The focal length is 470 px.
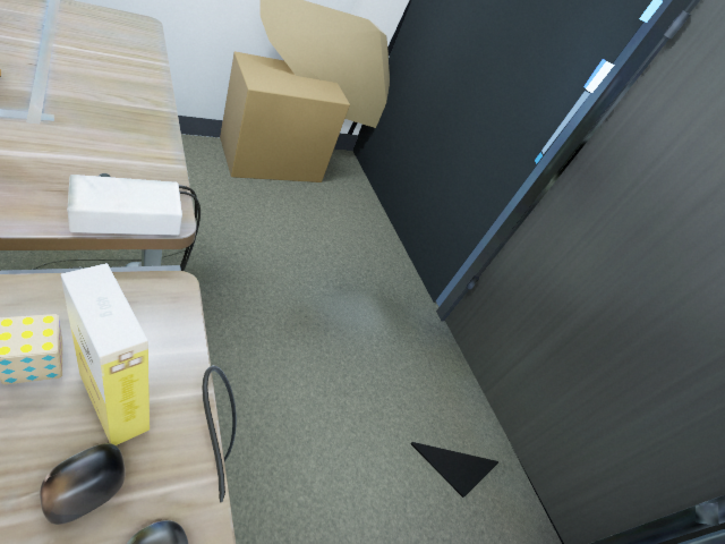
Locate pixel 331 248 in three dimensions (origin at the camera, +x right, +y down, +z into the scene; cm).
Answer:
(-13.9, -10.4, 210.1)

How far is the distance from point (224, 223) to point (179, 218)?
1348 millimetres

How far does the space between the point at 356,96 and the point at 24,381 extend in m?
2.05

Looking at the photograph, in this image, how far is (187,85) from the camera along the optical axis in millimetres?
2098

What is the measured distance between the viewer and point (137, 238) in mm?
669

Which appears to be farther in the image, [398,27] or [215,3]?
[398,27]

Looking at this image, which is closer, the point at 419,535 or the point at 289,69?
the point at 419,535

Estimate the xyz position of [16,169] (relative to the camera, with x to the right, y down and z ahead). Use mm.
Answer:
(-496, -147, 673)

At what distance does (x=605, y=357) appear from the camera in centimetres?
138.7

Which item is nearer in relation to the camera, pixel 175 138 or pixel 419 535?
pixel 175 138

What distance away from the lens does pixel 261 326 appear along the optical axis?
1.69 meters

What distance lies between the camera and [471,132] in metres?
1.84

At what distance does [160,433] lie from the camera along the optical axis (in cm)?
54.4

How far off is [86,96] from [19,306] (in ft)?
1.44

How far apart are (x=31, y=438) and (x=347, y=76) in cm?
203.2

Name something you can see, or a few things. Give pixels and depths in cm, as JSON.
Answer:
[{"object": "white yellow tall box", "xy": [92, 292], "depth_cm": 44.1}, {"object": "white power strip box", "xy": [117, 209], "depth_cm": 63.0}]

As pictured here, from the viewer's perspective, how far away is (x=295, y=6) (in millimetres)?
1871

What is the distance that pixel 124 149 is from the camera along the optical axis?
77.9 centimetres
